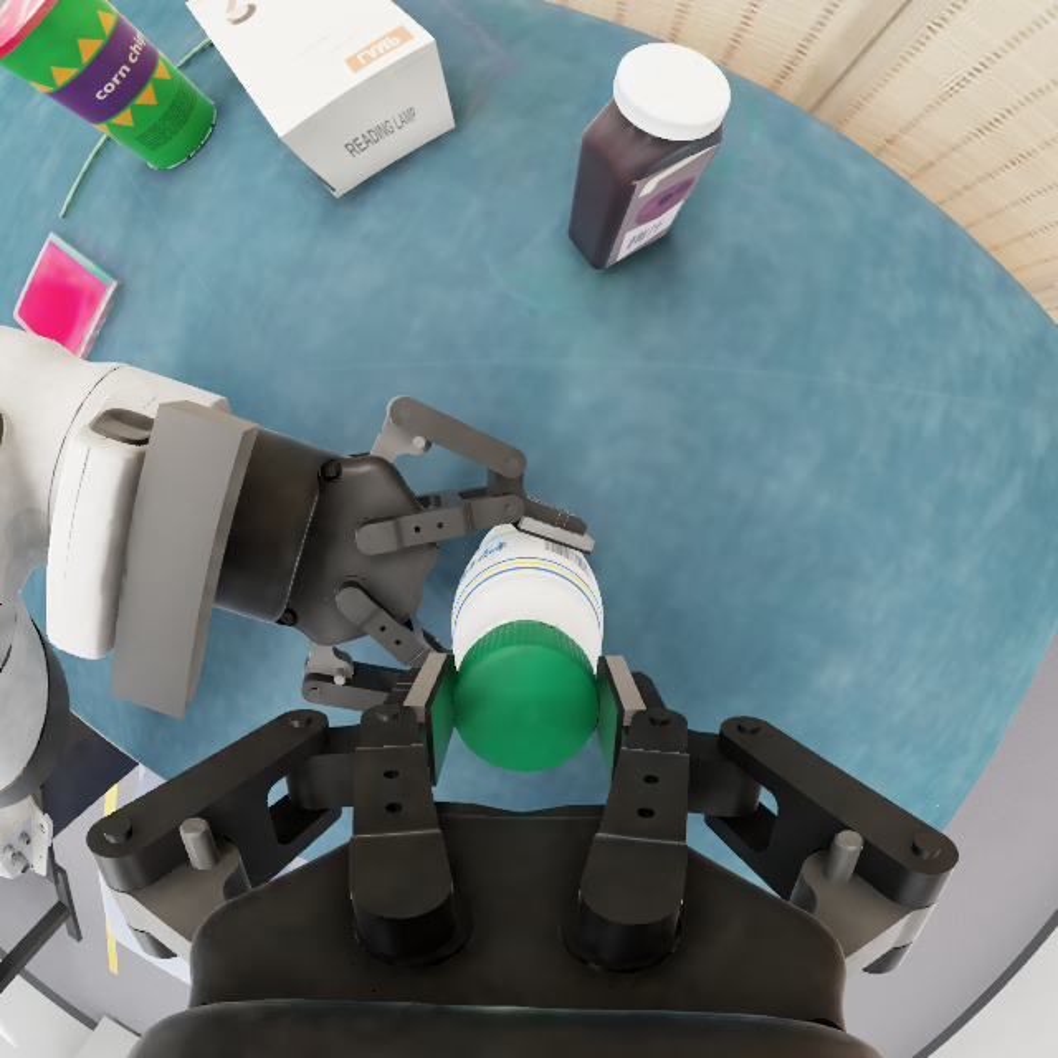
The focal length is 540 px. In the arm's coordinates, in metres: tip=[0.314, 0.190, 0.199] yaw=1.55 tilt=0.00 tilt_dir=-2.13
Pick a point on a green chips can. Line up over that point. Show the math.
Green chips can: pixel (142, 104)
Where the gripper would land: (531, 561)
Gap right in the picture ≈ -0.265 m
Gap up in the picture ≈ 0.319 m
Picture right, in the arm's axes = (cos(yaw), sin(yaw)) = (cos(1.55), sin(1.55)) = (0.021, 1.000)
Picture up, in the arm's axes = (-sin(yaw), cos(yaw)) = (-1.000, 0.021)
Move = gap right * picture right + gap up * picture up = -0.265 * (0.021, 1.000) + 0.319 * (-1.000, 0.021) = (-0.325, -0.258) m
New position = tip + move = (0.314, 0.190) + (-0.325, -0.258) = (-0.011, -0.068) m
Length of the move = sqrt((-0.325)^2 + (-0.258)^2) = 0.415 m
Lined up already (within 0.02 m)? 0.415 >= 0.02, so no
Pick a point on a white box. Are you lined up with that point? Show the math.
White box: pixel (328, 95)
Where the gripper would land: (531, 561)
Gap right in the picture ≈ -0.113 m
Gap up in the picture ≈ 0.270 m
Picture right, in the arm's axes = (cos(yaw), sin(yaw)) = (cos(1.55), sin(1.55)) = (0.021, 1.000)
Picture up, in the arm's axes = (-sin(yaw), cos(yaw)) = (-1.000, 0.021)
Move = gap right * picture right + gap up * picture up = -0.113 * (0.021, 1.000) + 0.270 * (-1.000, 0.021) = (-0.272, -0.107) m
New position = tip + move = (0.314, 0.190) + (-0.272, -0.107) = (0.042, 0.083) m
Length of the move = sqrt((-0.272)^2 + (-0.107)^2) = 0.292 m
Lined up (within 0.02 m)? 0.292 >= 0.02, so no
